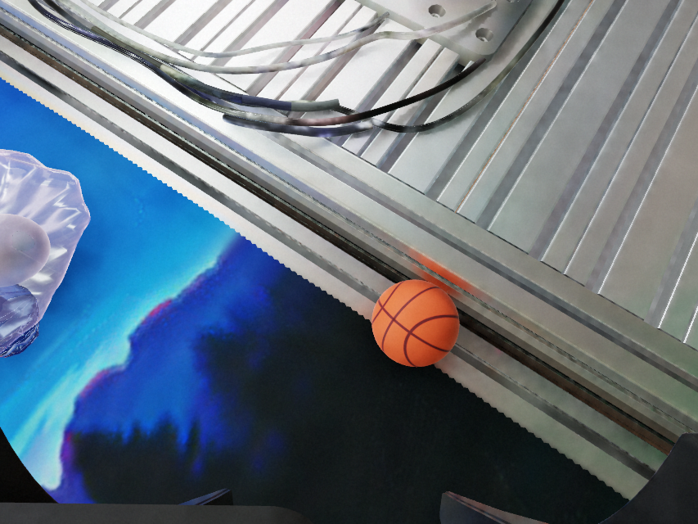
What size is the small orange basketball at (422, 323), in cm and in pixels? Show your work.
True span ≈ 6.0 cm
Endpoints: (371, 323), (458, 323)
Apparent span = 458 − 371 = 87 px
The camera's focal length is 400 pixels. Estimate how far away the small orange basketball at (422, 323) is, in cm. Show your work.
Depth = focal length × true span / apparent span = 400 × 6.0 / 87 = 27.6 cm
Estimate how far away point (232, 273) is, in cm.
33.9
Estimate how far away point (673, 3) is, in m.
0.362
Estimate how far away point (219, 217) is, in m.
0.358
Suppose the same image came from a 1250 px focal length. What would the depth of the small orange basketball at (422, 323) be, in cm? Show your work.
Depth = focal length × true span / apparent span = 1250 × 6.0 / 87 = 86.2 cm
